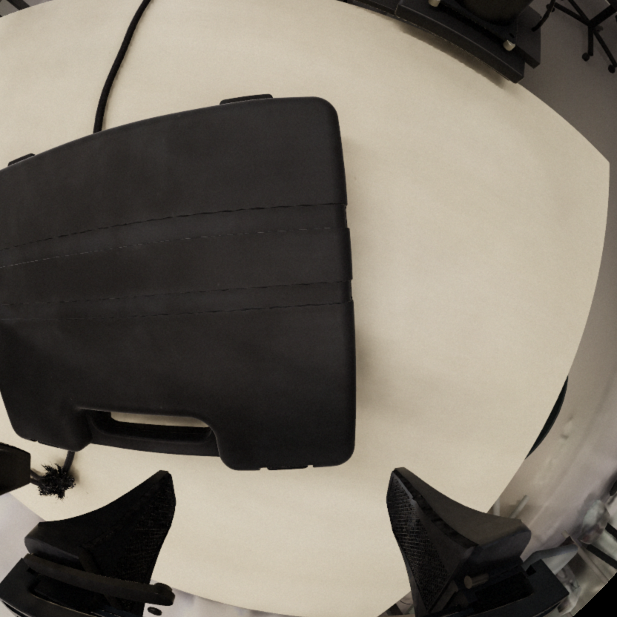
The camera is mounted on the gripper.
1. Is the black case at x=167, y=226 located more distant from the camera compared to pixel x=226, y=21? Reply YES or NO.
NO.
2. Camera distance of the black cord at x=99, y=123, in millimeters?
170 mm or so.
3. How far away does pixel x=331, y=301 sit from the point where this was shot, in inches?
Close to 5.9 in.
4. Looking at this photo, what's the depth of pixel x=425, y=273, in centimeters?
Somewhere near 20.9 cm.
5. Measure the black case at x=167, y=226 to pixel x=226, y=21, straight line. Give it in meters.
~0.202 m
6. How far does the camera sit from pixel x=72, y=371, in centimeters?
The depth is 14.4 cm.
